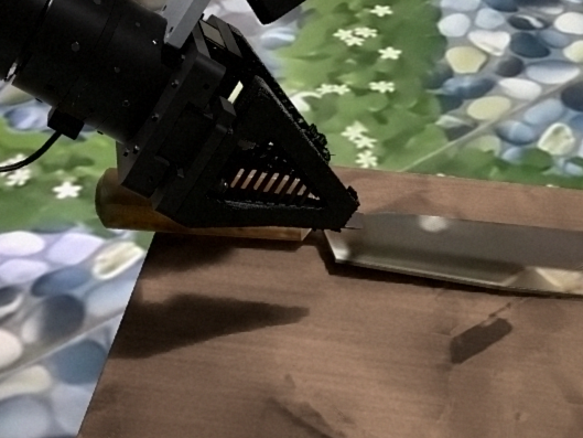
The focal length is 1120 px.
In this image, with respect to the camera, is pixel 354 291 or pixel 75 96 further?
pixel 354 291

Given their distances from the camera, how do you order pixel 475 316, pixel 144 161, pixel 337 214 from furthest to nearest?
1. pixel 475 316
2. pixel 337 214
3. pixel 144 161

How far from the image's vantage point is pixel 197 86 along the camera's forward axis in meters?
0.448

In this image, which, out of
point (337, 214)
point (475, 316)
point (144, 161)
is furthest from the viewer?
point (475, 316)

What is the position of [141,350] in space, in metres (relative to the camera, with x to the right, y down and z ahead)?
(-0.071, 0.062, 0.530)

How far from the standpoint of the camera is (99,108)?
0.471 metres

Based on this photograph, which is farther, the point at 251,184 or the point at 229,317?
the point at 229,317

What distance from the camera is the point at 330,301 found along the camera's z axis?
0.554 meters

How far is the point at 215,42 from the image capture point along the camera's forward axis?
19.05 inches

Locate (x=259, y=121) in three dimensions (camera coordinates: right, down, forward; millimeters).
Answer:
(-13, -39, 455)

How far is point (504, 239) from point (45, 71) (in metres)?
0.251

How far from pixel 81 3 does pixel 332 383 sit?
201 mm

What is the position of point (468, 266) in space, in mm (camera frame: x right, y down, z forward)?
(89, 24, 561)

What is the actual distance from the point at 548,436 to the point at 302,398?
0.110m

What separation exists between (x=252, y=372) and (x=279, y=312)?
4.1 cm

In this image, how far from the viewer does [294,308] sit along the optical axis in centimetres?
55.1

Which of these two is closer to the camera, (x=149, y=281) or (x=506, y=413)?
(x=506, y=413)

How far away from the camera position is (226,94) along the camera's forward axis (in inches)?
21.23

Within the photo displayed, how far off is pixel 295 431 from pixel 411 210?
0.543ft

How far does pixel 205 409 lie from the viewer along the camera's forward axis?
1.646ft

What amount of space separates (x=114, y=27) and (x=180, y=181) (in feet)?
0.226

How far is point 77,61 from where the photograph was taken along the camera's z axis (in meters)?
0.459

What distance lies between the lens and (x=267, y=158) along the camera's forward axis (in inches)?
18.80
